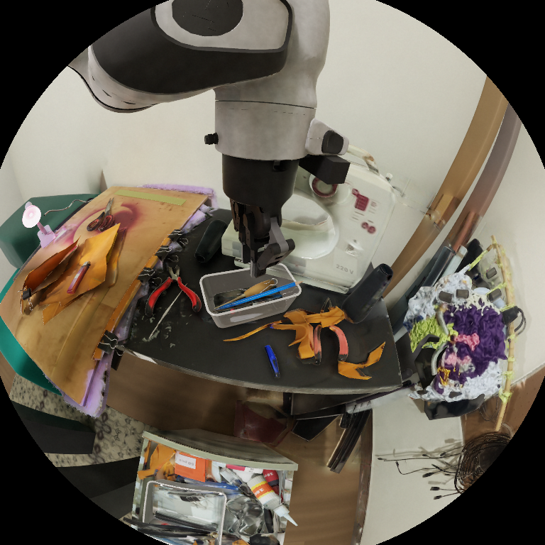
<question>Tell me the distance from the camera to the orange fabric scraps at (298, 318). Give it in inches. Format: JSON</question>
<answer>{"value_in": 13.5}</answer>
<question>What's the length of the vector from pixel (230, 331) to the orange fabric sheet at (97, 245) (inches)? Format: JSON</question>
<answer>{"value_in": 15.0}</answer>
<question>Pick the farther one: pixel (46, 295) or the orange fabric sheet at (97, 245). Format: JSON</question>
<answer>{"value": "orange fabric sheet at (97, 245)"}</answer>
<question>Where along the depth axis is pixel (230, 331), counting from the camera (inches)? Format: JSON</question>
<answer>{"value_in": 12.5}</answer>
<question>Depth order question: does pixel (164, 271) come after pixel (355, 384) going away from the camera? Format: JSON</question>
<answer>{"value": true}</answer>
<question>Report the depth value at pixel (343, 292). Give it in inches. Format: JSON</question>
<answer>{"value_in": 16.1}</answer>
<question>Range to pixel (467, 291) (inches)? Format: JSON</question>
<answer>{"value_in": 12.4}</answer>
